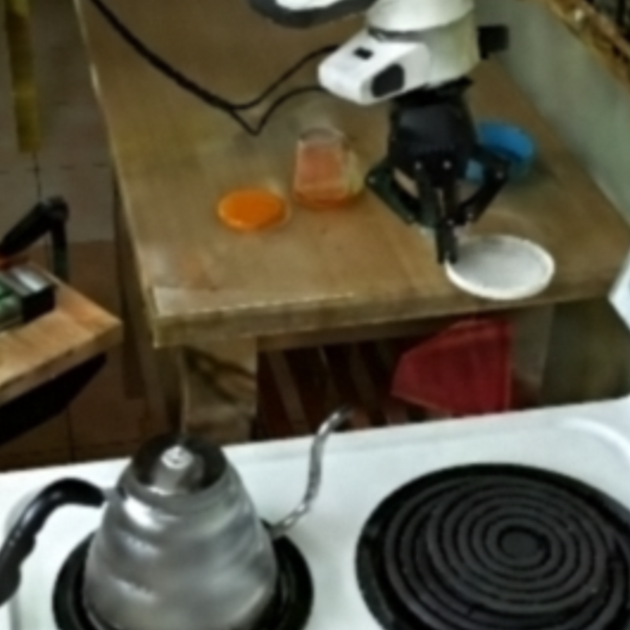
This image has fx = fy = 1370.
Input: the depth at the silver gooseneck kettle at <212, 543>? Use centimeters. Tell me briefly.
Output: 93.9 cm.
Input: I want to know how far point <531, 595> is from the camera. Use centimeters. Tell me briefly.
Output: I'd say 99.8 cm.
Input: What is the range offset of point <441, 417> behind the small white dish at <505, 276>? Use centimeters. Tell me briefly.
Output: 51.5 cm farther.
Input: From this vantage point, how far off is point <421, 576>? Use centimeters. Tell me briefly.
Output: Close to 102.5 cm.
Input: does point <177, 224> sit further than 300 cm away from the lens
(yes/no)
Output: No
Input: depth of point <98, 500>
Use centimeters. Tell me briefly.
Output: I'd estimate 92.6 cm.
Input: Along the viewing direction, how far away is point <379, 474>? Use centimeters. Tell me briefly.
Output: It's about 113.2 cm away.
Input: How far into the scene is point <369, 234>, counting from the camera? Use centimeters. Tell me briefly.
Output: 145.0 cm.
